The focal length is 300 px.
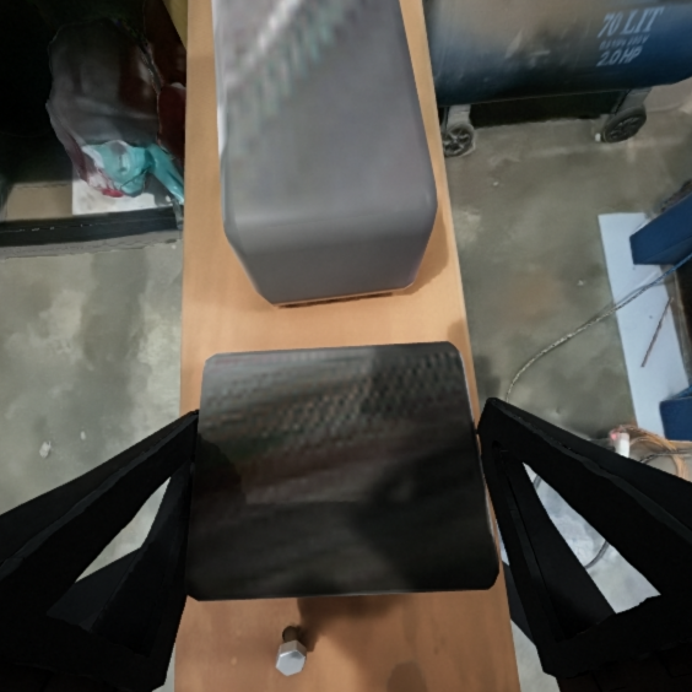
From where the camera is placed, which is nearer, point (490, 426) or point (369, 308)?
point (490, 426)

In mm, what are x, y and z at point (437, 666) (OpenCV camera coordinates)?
(35, 127, 97)

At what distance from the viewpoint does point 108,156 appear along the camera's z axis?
80.8cm

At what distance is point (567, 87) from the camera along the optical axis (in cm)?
106.6

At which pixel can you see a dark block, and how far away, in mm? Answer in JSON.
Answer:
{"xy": [311, 512], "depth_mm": 71}

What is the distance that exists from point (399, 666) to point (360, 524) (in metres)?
0.086

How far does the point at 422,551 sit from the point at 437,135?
0.190m

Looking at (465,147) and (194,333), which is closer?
(194,333)

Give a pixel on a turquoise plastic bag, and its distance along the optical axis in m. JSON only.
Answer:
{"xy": [160, 169], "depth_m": 0.822}

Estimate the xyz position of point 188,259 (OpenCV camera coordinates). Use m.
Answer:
(-0.077, -0.037, 0.153)

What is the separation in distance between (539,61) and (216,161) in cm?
119.4

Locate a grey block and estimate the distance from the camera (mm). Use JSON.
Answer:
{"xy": [324, 112], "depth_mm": 111}

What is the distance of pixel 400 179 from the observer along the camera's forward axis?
102 millimetres

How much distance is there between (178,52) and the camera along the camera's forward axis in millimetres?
1004

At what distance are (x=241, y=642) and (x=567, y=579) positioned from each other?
0.119m

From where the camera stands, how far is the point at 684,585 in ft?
0.122

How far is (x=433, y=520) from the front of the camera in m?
0.070

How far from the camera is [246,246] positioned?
10.3 cm

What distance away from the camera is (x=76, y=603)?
25.3 cm
